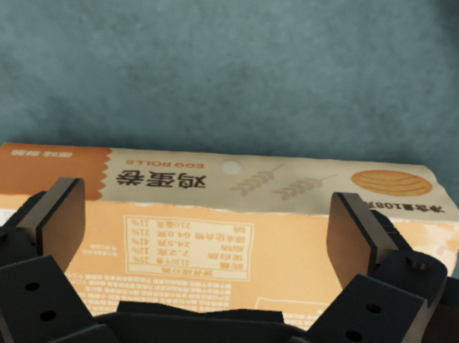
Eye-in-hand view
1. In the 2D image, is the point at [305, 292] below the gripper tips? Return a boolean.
true
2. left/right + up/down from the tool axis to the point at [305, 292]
right by 4.6 centimetres / down by 6.7 centimetres
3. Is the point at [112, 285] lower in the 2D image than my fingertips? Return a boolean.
true
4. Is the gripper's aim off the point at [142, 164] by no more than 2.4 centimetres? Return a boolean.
false
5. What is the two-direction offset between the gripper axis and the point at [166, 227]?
left by 1.9 centimetres / down by 3.3 centimetres
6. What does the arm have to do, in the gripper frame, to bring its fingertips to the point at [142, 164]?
left by 3.4 centimetres / down by 1.5 centimetres / forward by 8.1 centimetres
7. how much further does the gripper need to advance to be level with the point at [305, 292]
roughly 5.2 centimetres
